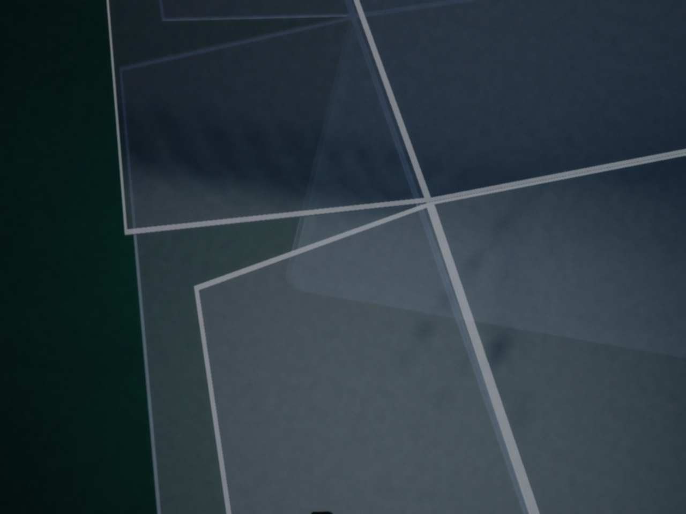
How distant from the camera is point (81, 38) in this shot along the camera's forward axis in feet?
0.605

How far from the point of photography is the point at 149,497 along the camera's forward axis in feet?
0.405

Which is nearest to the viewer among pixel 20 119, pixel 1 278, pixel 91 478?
pixel 91 478

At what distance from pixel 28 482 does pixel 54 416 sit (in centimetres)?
1.4

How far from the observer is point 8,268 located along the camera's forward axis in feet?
0.482

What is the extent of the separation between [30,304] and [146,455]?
49mm

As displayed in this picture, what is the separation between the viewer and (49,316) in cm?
14.1

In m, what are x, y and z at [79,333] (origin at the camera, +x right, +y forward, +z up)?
(-0.063, 0.140, -0.018)

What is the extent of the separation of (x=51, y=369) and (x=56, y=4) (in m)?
0.125

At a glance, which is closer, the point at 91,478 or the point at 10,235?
the point at 91,478

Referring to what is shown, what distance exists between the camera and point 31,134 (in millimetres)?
167

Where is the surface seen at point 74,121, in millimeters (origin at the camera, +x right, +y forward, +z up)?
(-78, 169, 39)

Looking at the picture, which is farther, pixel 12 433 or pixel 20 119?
pixel 20 119

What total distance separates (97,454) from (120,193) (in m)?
0.068

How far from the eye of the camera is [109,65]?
0.179 metres

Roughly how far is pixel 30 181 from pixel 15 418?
2.55 inches

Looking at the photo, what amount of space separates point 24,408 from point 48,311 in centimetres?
2.4

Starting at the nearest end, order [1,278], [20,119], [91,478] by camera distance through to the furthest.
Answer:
[91,478] < [1,278] < [20,119]

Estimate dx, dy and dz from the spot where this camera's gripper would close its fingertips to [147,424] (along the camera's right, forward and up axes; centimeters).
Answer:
(-4.0, 2.8, 1.2)

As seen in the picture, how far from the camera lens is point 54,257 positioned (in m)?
0.149

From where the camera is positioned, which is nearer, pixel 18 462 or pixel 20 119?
pixel 18 462

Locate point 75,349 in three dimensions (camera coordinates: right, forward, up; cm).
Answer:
(-6.3, 13.8, -2.2)

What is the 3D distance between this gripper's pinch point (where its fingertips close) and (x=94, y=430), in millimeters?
59

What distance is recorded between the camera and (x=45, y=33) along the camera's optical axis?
0.185 meters

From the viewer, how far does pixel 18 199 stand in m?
0.156
